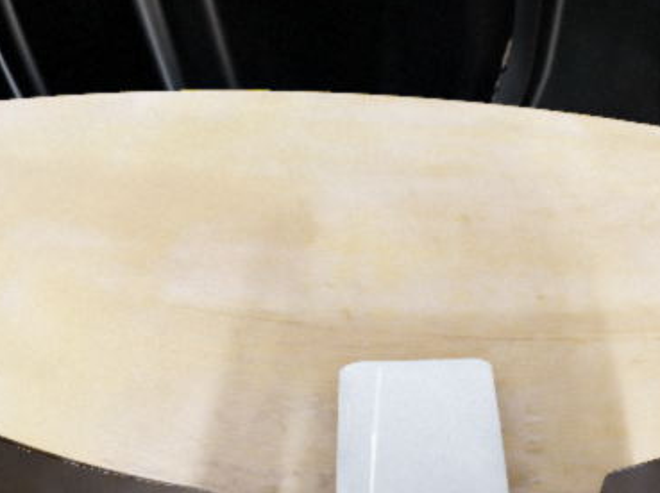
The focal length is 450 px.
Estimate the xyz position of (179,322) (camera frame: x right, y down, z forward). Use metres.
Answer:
(-0.054, 0.028, 0.154)

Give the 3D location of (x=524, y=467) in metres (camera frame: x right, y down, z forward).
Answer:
(0.056, 0.067, 0.113)

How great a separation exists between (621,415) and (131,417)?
0.524 ft

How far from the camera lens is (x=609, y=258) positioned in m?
0.16

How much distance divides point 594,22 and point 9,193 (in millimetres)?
345

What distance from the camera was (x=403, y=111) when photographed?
0.763ft

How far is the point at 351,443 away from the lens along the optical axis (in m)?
0.10

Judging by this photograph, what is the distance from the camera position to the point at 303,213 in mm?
186

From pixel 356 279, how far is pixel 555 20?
7.05 inches

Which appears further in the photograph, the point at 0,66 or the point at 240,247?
the point at 0,66

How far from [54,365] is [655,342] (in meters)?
0.22

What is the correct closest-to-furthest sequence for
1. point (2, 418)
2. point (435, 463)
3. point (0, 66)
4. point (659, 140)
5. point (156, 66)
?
1. point (435, 463)
2. point (2, 418)
3. point (659, 140)
4. point (156, 66)
5. point (0, 66)

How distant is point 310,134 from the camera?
22.2 cm

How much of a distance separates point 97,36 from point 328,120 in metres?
0.24

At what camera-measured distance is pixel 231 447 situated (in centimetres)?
12.4

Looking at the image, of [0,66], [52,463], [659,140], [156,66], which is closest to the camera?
[52,463]

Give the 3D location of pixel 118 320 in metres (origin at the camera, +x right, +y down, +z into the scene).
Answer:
(-0.079, 0.029, 0.155)

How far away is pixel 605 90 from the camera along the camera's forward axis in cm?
22.5

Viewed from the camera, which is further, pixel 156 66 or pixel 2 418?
pixel 156 66

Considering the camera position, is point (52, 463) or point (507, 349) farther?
point (507, 349)

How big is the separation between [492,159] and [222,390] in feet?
0.52

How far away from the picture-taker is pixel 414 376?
10.9 cm

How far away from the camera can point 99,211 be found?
19.3 cm
